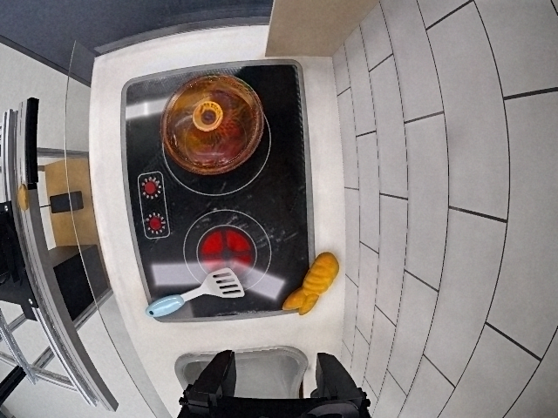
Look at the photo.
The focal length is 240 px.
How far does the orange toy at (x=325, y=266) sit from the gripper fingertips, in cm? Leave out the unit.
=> 12.4
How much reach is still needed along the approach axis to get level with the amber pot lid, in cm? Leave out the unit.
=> 2.8
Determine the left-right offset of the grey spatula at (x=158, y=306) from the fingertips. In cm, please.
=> left 13.0
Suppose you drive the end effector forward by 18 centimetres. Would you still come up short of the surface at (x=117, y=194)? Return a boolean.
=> False
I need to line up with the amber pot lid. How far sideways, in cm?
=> left 5.1
